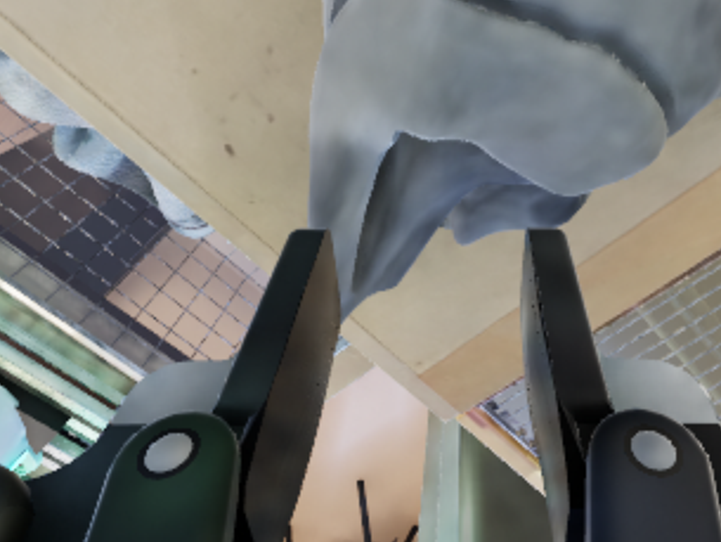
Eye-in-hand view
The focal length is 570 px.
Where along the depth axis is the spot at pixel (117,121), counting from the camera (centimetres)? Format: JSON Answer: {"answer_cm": 32.5}
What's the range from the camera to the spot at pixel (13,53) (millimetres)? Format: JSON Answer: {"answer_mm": 314}
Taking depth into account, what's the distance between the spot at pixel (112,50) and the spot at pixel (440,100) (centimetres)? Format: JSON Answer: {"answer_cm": 22.8}
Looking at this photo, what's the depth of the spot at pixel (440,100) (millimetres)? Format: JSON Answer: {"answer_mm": 139}
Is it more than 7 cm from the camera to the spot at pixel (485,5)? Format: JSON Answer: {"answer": true}
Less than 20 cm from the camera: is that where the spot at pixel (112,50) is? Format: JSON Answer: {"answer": false}
